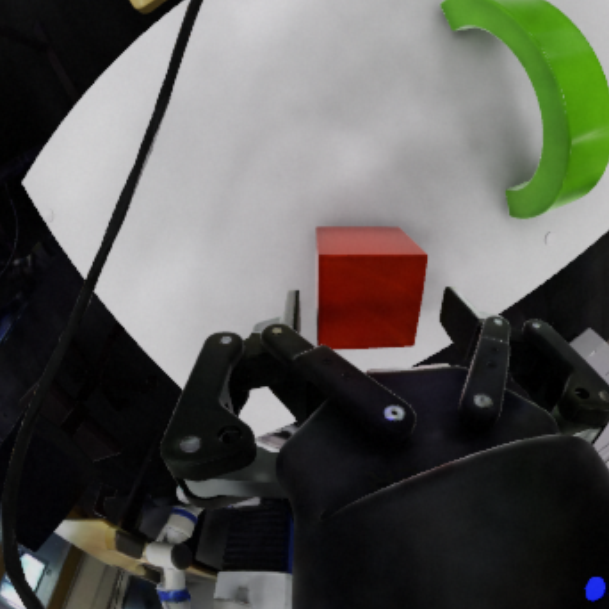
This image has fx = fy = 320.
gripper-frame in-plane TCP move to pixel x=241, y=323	left by 0.08 m and down by 0.04 m
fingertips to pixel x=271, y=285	0.06 m
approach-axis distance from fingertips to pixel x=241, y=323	0.03 m
